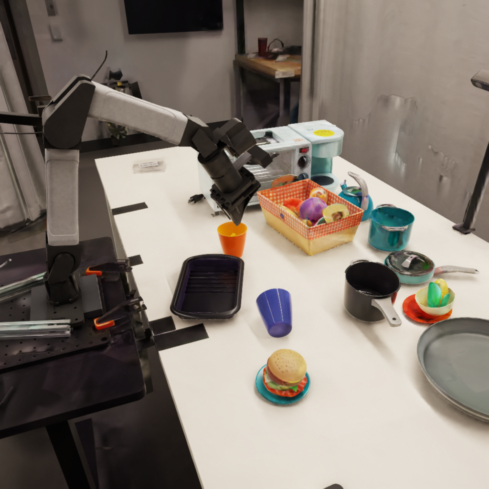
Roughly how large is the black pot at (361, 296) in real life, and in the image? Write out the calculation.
Physical span ≈ 13.5 cm
Opposite edges: (372, 261), (372, 321)
Span in pixels = 321 - 261 = 60 px
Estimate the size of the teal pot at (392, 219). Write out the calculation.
Physical span ≈ 10.9 cm
Opposite edges: (369, 223), (411, 233)
Span in pixels = sqrt((411 - 369)^2 + (233 - 223)^2) = 43 px
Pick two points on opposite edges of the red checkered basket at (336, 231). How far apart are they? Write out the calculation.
Physical span ≈ 29.3 cm
Opposite edges: (263, 190), (351, 241)
Span in pixels = sqrt((351 - 263)^2 + (241 - 190)^2) = 102 px
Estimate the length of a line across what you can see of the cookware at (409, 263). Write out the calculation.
Physical span ≈ 10.9 cm
Opposite edges: (387, 263), (433, 263)
Span in pixels = 433 - 387 = 46 px
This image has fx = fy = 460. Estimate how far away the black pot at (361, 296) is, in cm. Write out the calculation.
Distance from the camera = focal length * physical span / span in pixels = 460 * 13.5 / 60 = 103.5 cm
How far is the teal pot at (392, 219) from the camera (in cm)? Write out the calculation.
Distance from the camera = focal length * physical span / span in pixels = 460 * 10.9 / 43 = 116.6 cm
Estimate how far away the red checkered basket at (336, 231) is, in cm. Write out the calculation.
Distance from the camera = focal length * physical span / span in pixels = 460 * 29.3 / 102 = 132.1 cm
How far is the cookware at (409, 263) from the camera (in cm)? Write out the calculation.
Distance from the camera = focal length * physical span / span in pixels = 460 * 10.9 / 46 = 109.0 cm
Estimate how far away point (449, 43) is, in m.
1.798
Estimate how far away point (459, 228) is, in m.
1.299
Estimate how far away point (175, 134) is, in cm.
89.3
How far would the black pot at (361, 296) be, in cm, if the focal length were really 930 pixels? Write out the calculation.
Distance from the camera = focal length * physical span / span in pixels = 930 * 13.5 / 60 = 209.2 cm
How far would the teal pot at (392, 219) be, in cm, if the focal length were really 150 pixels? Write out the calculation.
Distance from the camera = focal length * physical span / span in pixels = 150 * 10.9 / 43 = 38.0 cm
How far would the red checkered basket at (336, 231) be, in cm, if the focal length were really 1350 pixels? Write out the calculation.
Distance from the camera = focal length * physical span / span in pixels = 1350 * 29.3 / 102 = 387.8 cm
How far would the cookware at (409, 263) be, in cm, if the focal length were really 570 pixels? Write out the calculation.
Distance from the camera = focal length * physical span / span in pixels = 570 * 10.9 / 46 = 135.1 cm
